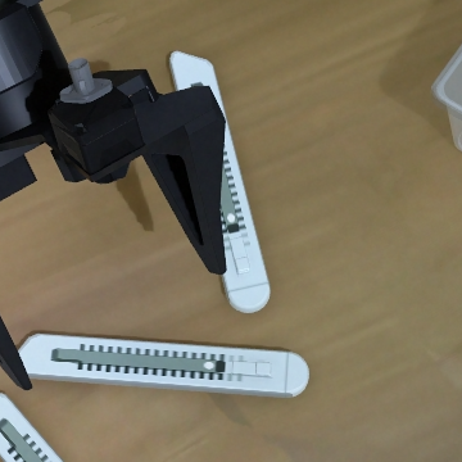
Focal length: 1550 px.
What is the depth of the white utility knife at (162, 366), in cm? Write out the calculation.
Physical span ≈ 2.4 cm
Edge pixels: (161, 388), (165, 342)
Span in pixels = √((165 - 161)² + (388 - 342)²) = 46 px
Distance = focal length · physical span / span in pixels = 1550 · 2.4 / 46 = 80.9 cm
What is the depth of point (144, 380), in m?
0.794
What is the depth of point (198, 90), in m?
0.654
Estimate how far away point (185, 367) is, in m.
0.794
